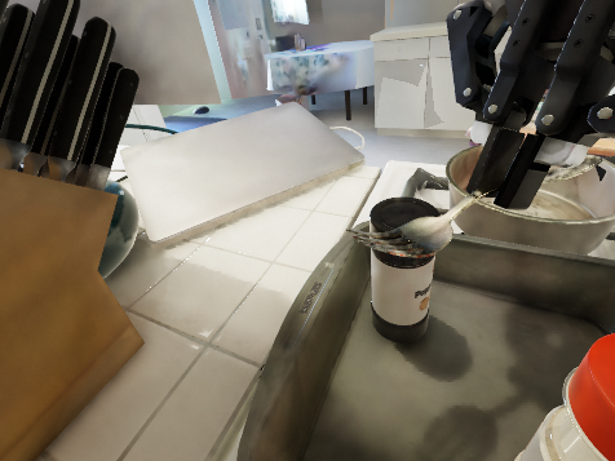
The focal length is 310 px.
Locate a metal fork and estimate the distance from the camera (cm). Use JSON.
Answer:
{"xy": [433, 236], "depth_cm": 15.2}

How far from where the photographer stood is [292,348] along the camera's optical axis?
208 mm

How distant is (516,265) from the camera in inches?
10.00

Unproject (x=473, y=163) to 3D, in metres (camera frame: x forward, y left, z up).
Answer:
(0.379, -0.206, 0.086)

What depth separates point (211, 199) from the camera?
1.491ft

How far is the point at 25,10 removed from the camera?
22.2cm

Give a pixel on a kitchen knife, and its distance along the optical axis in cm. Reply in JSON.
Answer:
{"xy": [39, 75], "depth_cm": 19.8}

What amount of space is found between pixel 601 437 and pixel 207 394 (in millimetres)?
236

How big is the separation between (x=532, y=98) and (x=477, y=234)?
0.185 meters

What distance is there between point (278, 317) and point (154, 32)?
0.867 feet

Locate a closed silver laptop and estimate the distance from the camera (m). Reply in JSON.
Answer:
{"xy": [297, 159], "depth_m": 0.519}

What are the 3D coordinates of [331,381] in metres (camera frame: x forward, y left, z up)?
(0.234, -0.017, -0.106)

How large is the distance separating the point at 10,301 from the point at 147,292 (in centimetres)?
15.7

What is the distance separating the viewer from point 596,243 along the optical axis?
279 millimetres

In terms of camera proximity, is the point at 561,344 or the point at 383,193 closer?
the point at 561,344

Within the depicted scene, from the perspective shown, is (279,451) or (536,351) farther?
(536,351)

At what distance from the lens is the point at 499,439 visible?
195 millimetres

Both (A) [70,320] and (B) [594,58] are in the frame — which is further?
(A) [70,320]

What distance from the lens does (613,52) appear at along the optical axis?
12.4 centimetres

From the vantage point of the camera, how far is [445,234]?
5.88 inches
